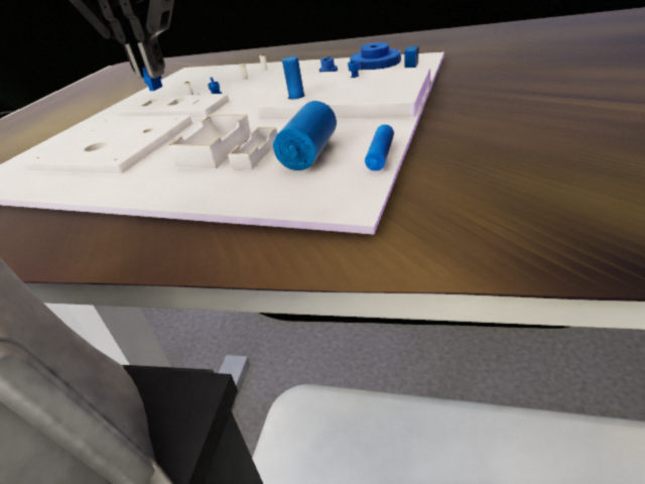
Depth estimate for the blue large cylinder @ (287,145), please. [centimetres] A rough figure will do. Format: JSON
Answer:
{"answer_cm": 31}
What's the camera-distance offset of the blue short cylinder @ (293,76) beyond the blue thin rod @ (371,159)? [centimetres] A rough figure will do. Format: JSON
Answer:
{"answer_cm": 10}
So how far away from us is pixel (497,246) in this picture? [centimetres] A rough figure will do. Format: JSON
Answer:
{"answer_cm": 23}
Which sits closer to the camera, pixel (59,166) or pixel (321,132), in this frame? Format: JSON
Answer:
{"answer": "pixel (321,132)"}
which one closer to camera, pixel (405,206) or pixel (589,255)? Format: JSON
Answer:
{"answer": "pixel (589,255)"}
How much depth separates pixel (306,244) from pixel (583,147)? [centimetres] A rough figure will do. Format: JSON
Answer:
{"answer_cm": 5}
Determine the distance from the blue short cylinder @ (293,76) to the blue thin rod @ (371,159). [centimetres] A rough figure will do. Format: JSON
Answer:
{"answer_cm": 16}
